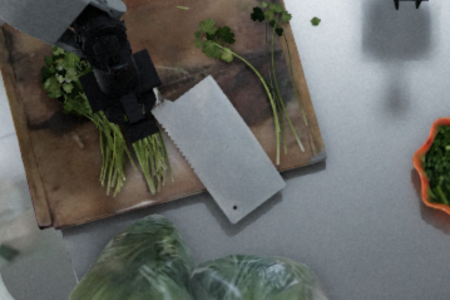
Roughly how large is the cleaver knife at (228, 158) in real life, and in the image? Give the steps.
Real span ≈ 19.0 cm
Opposite edges: (182, 95), (260, 203)
Apparent span = √((260 - 182)² + (203 - 95)²) = 133 px
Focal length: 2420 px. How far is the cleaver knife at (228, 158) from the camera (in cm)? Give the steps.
Distance from the camera = focal length · real span / apparent span = 2420 · 19.0 / 133 = 345.7 cm
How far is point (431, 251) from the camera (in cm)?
341.5
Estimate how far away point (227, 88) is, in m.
3.45
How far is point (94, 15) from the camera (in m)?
3.20
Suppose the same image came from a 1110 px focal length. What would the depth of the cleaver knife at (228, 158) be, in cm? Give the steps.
Distance from the camera = focal length · real span / apparent span = 1110 · 19.0 / 133 = 158.6 cm
